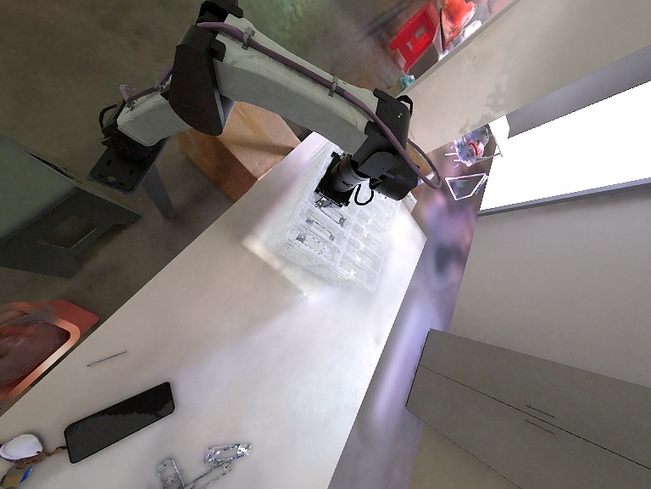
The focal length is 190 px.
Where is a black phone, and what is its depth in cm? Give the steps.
Location: (82, 432)
Edges: (111, 405), (127, 436)
Span in the image = √((127 - 111)² + (436 - 405)²) = 35 px
True span ≈ 7.9 cm
Distance = focal length × true span / span in the image = 190 × 7.9 / 35 = 42.9 cm
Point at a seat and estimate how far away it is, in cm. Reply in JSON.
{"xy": [36, 186], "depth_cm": 55.2}
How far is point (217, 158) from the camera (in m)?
0.953
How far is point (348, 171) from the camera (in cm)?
32.4
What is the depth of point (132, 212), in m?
0.931
